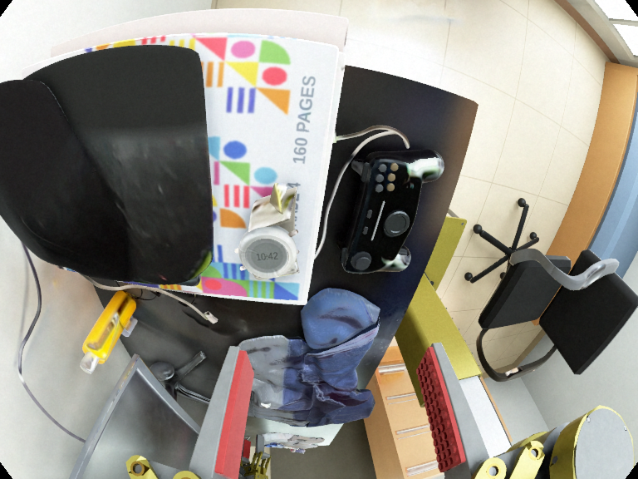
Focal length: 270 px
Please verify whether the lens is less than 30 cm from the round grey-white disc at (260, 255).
yes
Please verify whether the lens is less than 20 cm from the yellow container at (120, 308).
no
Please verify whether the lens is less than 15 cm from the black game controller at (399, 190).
no
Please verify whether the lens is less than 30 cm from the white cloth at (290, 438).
no
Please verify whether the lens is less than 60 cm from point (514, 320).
no
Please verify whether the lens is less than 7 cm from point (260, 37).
no
